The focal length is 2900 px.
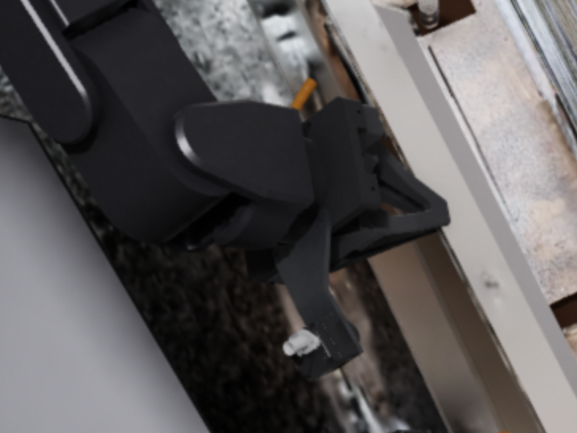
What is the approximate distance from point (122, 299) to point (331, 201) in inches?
17.56

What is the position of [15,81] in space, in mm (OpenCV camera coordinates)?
(-138, -68, 1471)

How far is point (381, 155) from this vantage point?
61.18 inches

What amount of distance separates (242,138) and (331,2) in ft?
0.549

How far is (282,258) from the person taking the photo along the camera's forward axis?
1.529 m

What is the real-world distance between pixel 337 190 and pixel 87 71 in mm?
148

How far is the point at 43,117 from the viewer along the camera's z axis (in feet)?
4.818

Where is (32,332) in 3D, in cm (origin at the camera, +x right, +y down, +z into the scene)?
(-17.0, 7.7, 192.6)

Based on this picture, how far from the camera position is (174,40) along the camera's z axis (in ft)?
4.882

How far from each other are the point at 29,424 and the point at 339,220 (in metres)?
0.478

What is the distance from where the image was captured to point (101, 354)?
1.921 meters

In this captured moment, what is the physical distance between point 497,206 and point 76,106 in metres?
0.319

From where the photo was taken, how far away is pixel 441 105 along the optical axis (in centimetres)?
168.4

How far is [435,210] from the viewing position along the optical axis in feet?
5.179

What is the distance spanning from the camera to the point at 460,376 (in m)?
2.070

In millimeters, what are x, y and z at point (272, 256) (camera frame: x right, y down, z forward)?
(-8, 21, 1542)

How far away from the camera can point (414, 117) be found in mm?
1610
